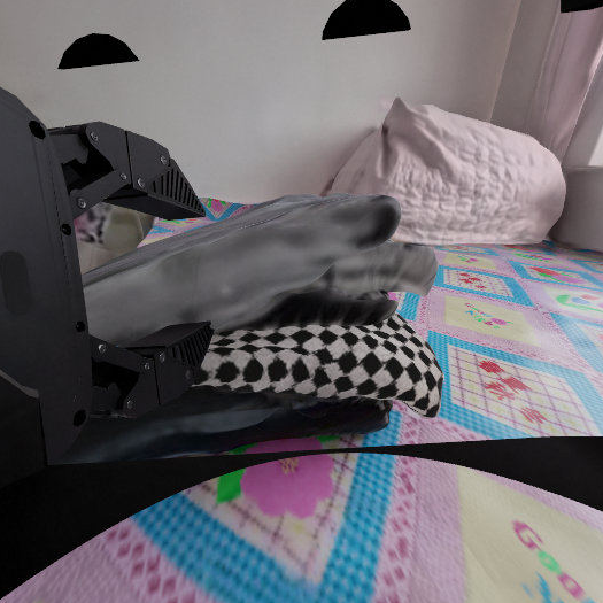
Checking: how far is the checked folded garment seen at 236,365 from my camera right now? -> 21.5 centimeters from the camera.
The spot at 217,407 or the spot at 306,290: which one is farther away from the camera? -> That would be the spot at 217,407.
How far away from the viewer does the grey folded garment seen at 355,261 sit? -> Estimated at 21.6 centimeters.
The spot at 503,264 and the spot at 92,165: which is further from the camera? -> The spot at 503,264, it's more distant.
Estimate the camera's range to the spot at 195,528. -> About 21.5 centimeters from the camera.
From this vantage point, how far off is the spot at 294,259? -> Maybe 17.5 centimeters.
